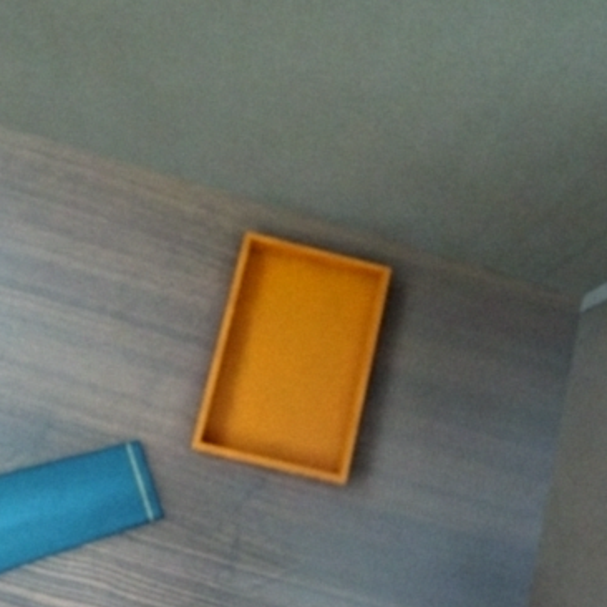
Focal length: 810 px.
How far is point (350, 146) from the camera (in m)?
0.95
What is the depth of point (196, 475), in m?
1.10
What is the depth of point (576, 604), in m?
0.98
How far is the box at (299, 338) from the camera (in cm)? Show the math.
Real size ≈ 30.7 cm
Endpoints: (268, 465), (321, 252)
Size in pixels = √((321 - 268)² + (465 - 252)²) = 219 px
Depth = focal length · real size / size in pixels = 810 · 30.7 / 219 = 113.5 cm
